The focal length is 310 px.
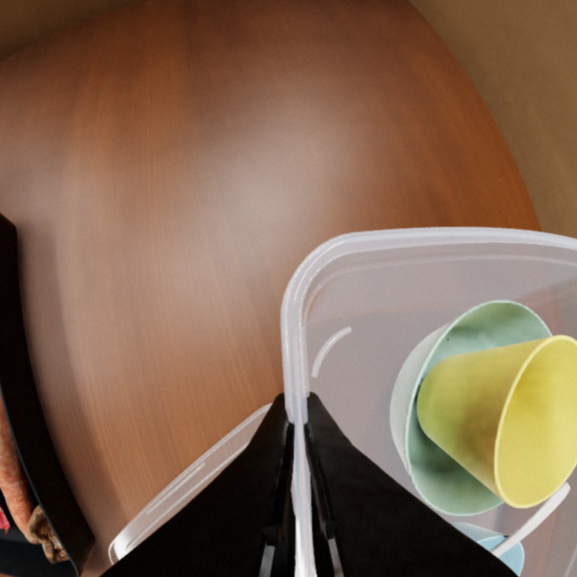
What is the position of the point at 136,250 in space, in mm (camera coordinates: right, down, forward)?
(-95, -24, 176)

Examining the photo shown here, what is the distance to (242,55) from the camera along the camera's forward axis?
209 millimetres

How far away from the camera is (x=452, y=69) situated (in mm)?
238

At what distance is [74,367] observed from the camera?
160 millimetres

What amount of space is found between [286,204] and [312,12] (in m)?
0.24

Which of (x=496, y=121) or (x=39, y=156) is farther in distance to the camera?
(x=496, y=121)

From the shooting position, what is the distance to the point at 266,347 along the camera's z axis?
0.18m

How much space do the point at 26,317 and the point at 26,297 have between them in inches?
0.55

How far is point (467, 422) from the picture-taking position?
10.5 centimetres

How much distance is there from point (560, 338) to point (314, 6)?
0.36 m

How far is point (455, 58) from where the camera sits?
9.61 inches

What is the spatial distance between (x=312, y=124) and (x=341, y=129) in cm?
2.2

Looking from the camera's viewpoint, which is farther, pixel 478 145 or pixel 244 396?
pixel 478 145

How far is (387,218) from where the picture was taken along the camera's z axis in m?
0.20

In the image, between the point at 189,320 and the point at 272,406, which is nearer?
the point at 272,406

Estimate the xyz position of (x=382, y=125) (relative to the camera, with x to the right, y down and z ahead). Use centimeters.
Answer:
(7.3, -12.7, 21.0)

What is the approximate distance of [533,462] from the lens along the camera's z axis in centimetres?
10.5
